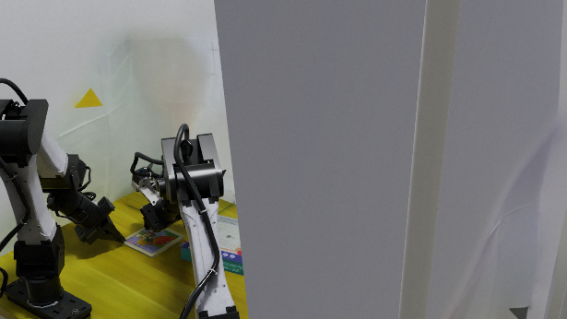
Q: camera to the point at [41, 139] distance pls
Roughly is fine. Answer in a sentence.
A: Relative to the camera, the point at [41, 139] sits at a depth of 4 feet.
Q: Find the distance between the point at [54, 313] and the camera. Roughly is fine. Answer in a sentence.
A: The camera sees the point at [54, 313] at a depth of 4 feet.
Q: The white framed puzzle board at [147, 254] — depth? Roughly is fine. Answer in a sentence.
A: The picture puts the white framed puzzle board at [147, 254] at a depth of 5 feet.
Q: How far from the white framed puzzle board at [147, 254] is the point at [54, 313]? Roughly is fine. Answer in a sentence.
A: The vector from the point at [54, 313] to the white framed puzzle board at [147, 254] has a length of 1 foot.
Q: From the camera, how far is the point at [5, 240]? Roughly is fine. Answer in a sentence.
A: From the viewpoint of this photo, the point at [5, 240] is 4 feet away.
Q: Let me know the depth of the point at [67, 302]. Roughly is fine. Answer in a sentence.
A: In camera coordinates, the point at [67, 302] has a depth of 4 feet.
